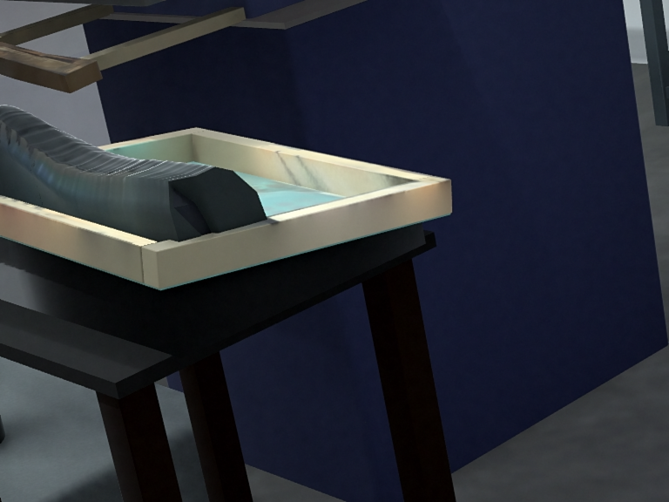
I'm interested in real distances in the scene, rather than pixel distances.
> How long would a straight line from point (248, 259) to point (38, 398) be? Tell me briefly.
roughly 1.0 meters
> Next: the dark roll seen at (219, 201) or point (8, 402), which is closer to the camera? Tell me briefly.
Should be the dark roll seen at (219, 201).
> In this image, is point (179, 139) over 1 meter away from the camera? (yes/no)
yes
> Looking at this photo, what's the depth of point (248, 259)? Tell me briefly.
Looks like 1.7 meters.
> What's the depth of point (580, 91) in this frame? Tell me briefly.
2.8 meters from the camera.
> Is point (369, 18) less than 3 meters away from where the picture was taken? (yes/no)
yes
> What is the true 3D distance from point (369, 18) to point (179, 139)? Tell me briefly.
I'd say 0.4 meters.
